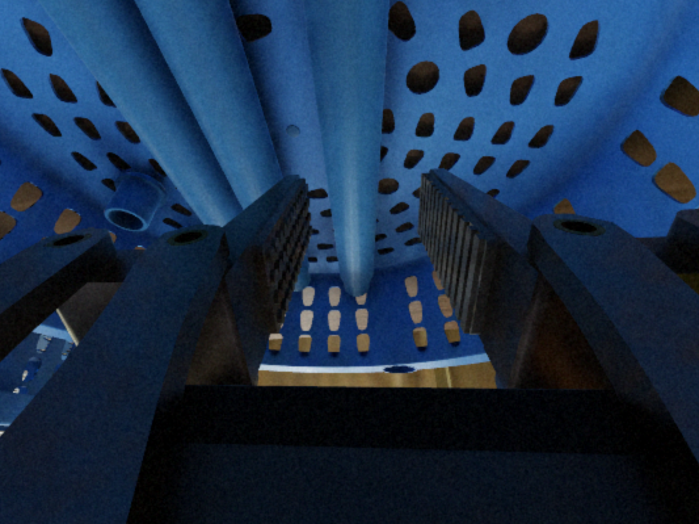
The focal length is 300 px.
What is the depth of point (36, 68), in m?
0.102
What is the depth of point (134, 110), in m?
0.090
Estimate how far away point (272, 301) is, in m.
0.062
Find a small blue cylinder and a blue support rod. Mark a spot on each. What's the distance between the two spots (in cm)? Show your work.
Small blue cylinder: pixel (125, 208), depth ≈ 12.8 cm
Blue support rod: pixel (350, 110), depth ≈ 8.9 cm
Gap in the image plane ≈ 9.7 cm
Depth gap = 12.8 − 8.9 = 3.9 cm
Total distance = √(gap in the image plane² + depth gap²) = √(9.7² + 3.9²) = 10.5 cm
